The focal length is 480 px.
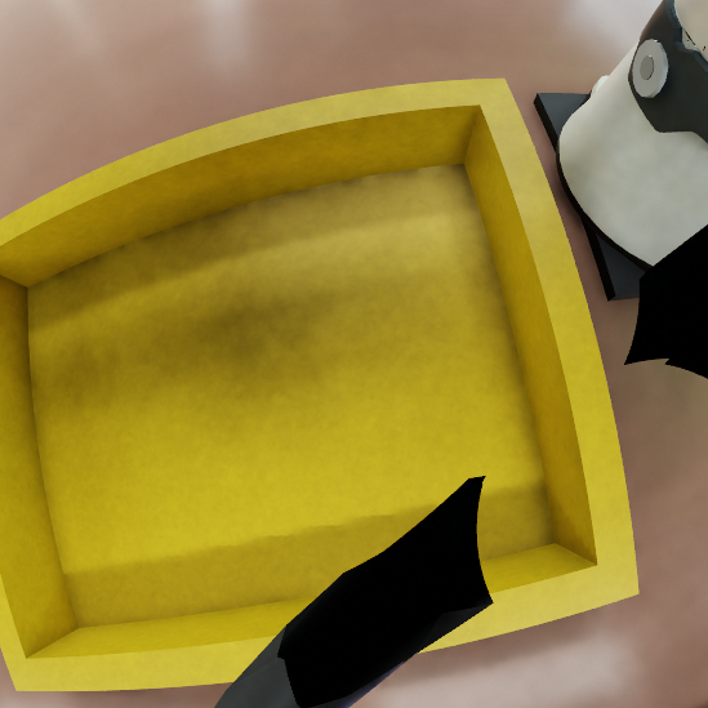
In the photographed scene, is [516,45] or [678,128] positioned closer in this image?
[678,128]

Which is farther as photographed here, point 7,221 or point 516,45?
point 516,45

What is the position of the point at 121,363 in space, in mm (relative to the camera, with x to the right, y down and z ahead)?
(-153, -1, 296)

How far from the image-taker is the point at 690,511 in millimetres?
255

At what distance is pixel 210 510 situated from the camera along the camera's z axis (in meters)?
0.272

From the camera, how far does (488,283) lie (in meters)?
0.290

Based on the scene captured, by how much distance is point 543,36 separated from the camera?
0.343 meters

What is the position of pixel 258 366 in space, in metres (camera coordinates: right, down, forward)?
(-0.057, 0.007, 0.288)

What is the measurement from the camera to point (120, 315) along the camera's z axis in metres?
0.303

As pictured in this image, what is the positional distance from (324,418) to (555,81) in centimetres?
32.2

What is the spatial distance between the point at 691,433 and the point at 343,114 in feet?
0.970

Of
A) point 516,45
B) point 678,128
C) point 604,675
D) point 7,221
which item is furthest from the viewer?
point 516,45

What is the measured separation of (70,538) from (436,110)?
0.352m

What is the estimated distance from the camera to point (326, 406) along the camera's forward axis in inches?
11.02

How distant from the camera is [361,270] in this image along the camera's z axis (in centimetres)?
29.7

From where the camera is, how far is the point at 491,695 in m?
0.238

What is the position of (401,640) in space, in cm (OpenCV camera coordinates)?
(0.2, 1.1, 1.6)

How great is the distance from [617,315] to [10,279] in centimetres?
42.4

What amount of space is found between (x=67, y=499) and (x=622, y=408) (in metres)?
0.374

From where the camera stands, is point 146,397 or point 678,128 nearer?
point 678,128

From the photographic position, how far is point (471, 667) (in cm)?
24.4

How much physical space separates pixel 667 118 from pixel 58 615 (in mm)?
459

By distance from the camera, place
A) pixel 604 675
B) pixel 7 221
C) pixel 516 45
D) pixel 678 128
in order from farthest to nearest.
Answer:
1. pixel 516 45
2. pixel 7 221
3. pixel 604 675
4. pixel 678 128
